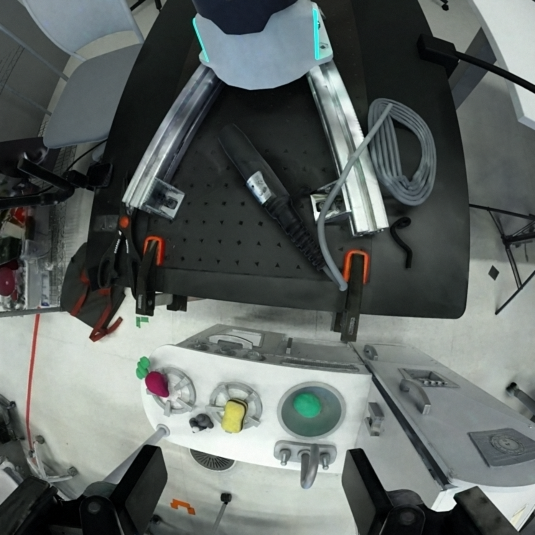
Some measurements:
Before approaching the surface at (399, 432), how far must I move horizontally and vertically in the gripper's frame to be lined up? right by 22 cm / down by 18 cm
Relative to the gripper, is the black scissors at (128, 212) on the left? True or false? true
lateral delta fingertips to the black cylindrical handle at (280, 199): right by 2 cm
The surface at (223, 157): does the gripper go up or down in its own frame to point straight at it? up
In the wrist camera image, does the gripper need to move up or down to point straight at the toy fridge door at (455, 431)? down
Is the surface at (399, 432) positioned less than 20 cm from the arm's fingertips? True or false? false
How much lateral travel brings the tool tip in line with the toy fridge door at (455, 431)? right by 28 cm
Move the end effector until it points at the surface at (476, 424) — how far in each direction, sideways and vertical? right by 33 cm / down by 16 cm
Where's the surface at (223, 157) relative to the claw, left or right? left
